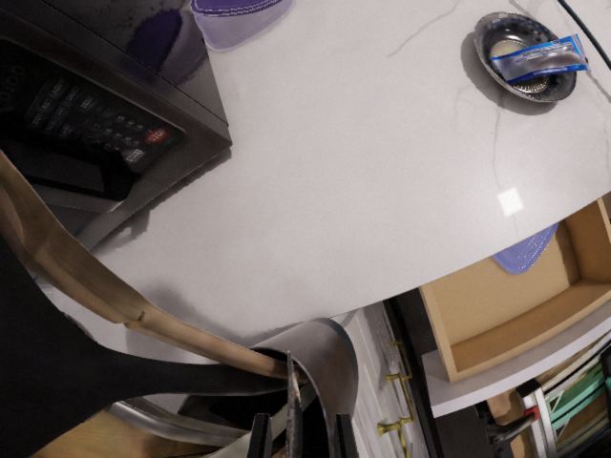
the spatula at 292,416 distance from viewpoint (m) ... 0.10
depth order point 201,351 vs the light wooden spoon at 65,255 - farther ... point 201,351
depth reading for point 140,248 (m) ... 0.38
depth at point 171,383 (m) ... 0.09
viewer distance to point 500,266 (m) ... 0.39
